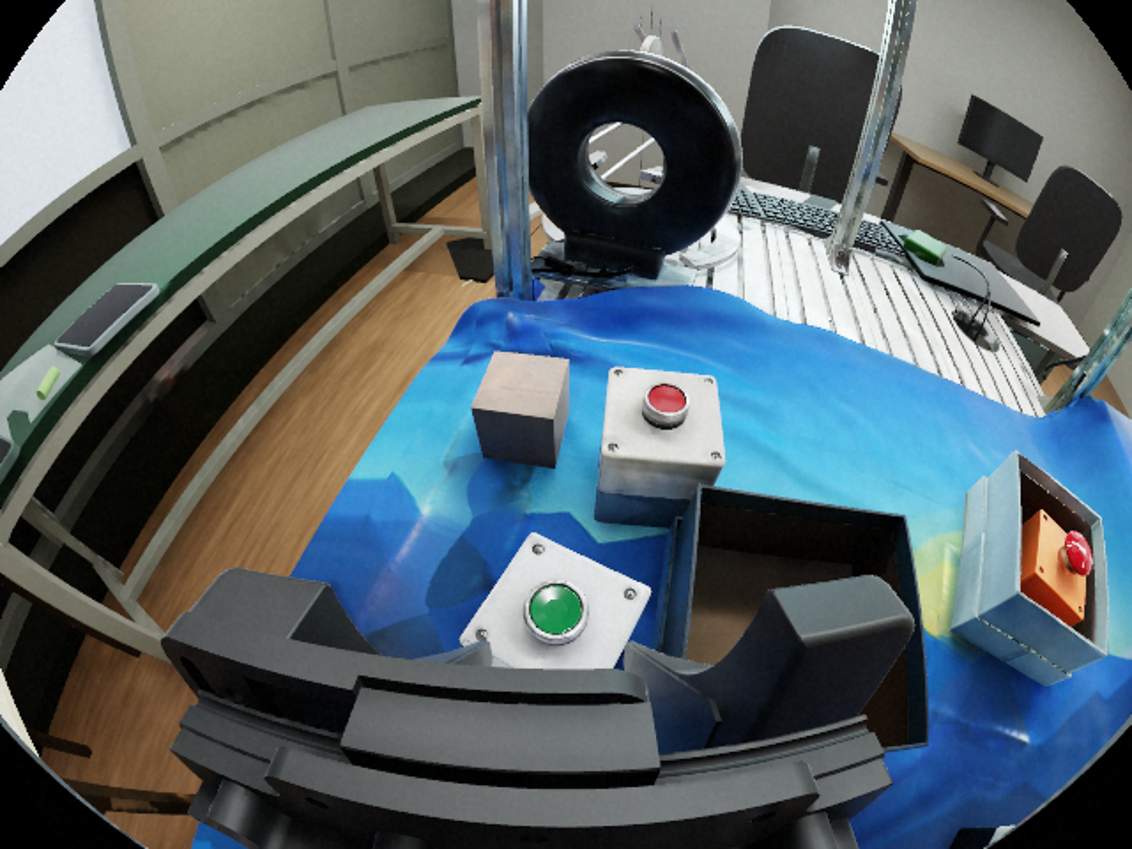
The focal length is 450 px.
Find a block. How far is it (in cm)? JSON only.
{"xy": [536, 423], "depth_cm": 30.3}
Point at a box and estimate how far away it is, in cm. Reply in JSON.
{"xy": [973, 549], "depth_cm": 25.7}
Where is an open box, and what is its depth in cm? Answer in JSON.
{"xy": [1000, 568], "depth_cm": 21.1}
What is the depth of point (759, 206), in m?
0.69
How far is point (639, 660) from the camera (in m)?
0.12
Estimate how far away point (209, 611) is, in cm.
4.2
